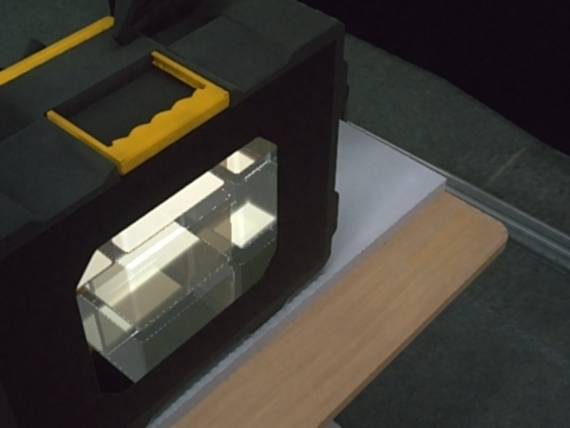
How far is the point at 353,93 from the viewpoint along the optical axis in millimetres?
2236

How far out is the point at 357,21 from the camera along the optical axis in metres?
2.343

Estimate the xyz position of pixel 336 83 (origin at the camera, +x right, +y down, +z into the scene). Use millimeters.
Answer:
(45, -116, 781)

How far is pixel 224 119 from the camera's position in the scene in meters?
0.679

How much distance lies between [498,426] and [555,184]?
0.673 metres

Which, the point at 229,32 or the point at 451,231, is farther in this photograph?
the point at 451,231

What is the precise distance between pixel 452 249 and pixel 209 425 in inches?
13.88

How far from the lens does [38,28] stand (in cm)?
244.1

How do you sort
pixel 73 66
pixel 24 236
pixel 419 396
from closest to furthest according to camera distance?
pixel 24 236
pixel 73 66
pixel 419 396

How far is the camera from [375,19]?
2299mm

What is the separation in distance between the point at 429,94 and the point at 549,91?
33.6cm

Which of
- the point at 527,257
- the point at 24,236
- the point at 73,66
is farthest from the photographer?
the point at 527,257

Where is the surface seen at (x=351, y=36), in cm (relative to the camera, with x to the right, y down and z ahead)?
(18.2, -48.8, 242.2)

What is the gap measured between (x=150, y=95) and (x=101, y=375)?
0.290 meters

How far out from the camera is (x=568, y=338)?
168.5 cm

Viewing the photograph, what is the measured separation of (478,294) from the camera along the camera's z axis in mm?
1762

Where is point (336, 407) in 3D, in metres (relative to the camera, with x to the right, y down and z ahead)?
(0.050, 0.189, 0.859)

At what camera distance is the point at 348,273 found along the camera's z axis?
3.221 ft

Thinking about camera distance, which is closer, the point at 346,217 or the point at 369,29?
the point at 346,217

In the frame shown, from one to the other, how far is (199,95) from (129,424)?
31.5 cm

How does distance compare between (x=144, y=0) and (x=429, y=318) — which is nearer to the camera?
(x=144, y=0)

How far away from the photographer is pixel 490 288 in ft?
5.819
